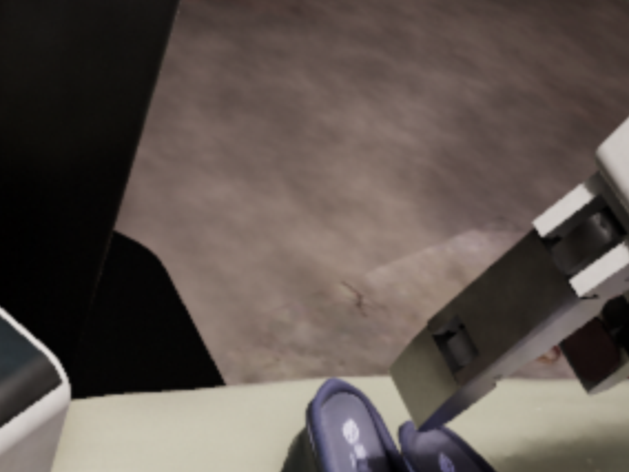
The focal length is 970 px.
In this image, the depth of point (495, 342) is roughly 43.2 cm.
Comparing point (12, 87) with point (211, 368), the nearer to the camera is point (12, 87).
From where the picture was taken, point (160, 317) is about 108.5 cm away.
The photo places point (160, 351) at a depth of 104.8 cm.
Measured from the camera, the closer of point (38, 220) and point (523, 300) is point (523, 300).
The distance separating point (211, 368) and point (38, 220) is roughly 37.8 cm.
